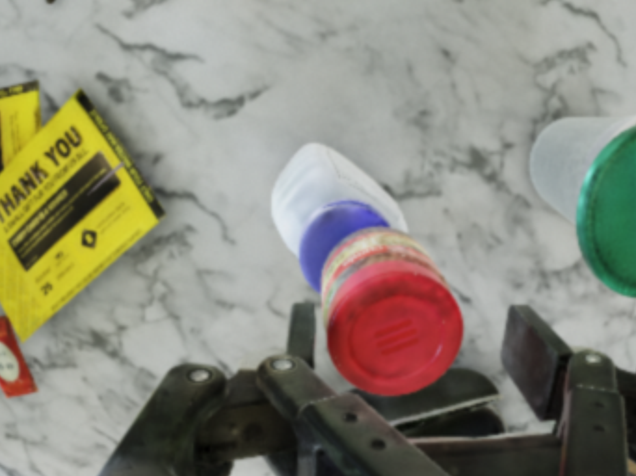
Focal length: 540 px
how do i move the hand so it points straight at the red capped jar located at column 363, row 253, left/right and up/down
[cm]
Go 1.4 centimeters left and 2.0 centimeters up.

Find the left/right offset of the yellow flat package located at column 41, row 251 relative to the tips of the gripper. [cm]
Roughly 21.8 centimeters left for the yellow flat package located at column 41, row 251.

Test item: indicate whether the spot at pixel column 571, row 110 is located left or right of the gripper.
My answer: right.

Ignoring left-right and up-down, how far ahead of the fingers along the gripper's pointing direction is the red capped jar located at column 363, row 253 in cm?
Close to 1.4 centimeters.

